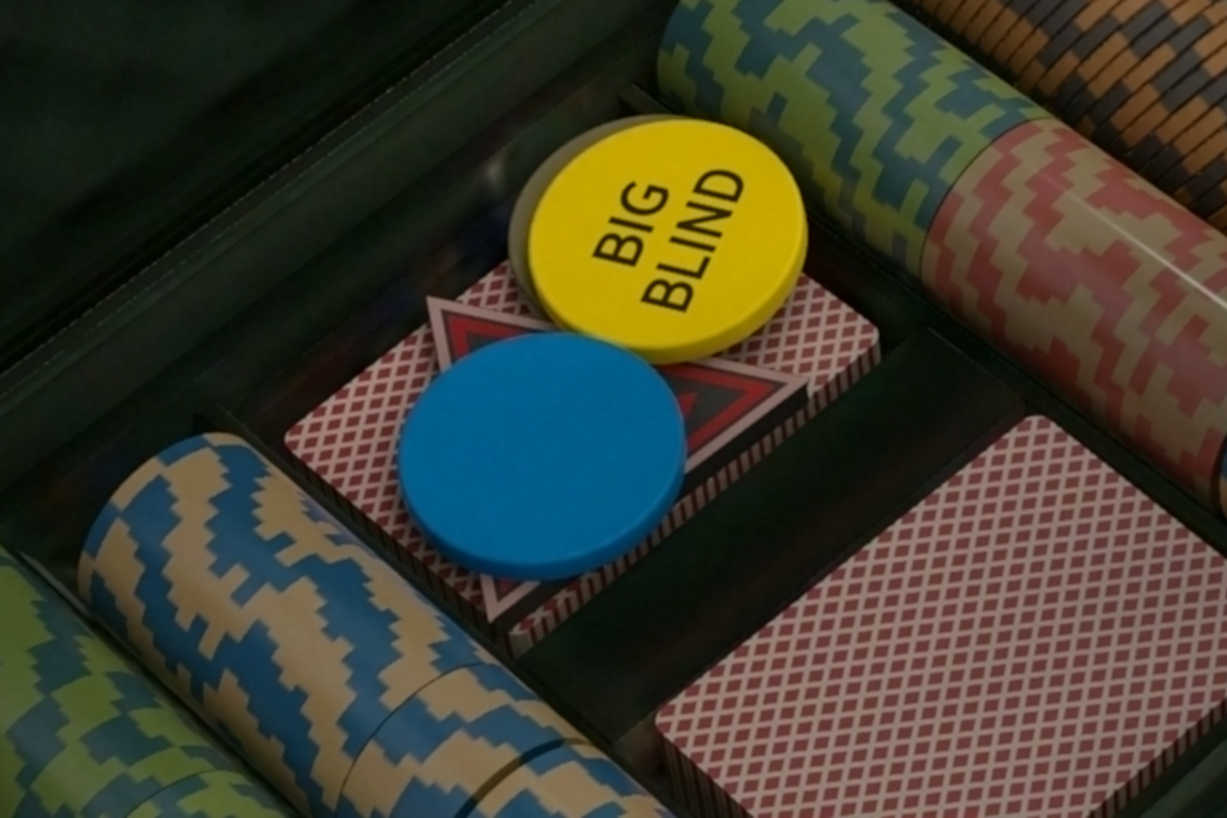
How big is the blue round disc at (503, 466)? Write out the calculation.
Real size ≈ 4.9 cm
Endpoints: (401, 492), (681, 422)
Size in the image = √((681 − 401)² + (492 − 422)²) = 289 px
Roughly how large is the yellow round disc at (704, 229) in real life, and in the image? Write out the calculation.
Real size ≈ 4.9 cm
Endpoints: (535, 286), (800, 198)
Size in the image = √((800 − 535)² + (286 − 198)²) = 279 px
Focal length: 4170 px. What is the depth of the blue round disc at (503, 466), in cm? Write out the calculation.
Distance from the camera = focal length × real size ÷ size in the image = 4170 × 4.9 ÷ 289 = 70.7 cm
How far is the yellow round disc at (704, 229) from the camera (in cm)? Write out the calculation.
Distance from the camera = focal length × real size ÷ size in the image = 4170 × 4.9 ÷ 279 = 73.2 cm
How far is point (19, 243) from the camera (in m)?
0.73
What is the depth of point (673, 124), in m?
0.75
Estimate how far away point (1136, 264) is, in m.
0.70
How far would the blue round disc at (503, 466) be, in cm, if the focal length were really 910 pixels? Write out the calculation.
Distance from the camera = focal length × real size ÷ size in the image = 910 × 4.9 ÷ 289 = 15.4 cm
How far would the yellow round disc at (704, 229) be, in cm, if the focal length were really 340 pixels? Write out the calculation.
Distance from the camera = focal length × real size ÷ size in the image = 340 × 4.9 ÷ 279 = 6.0 cm
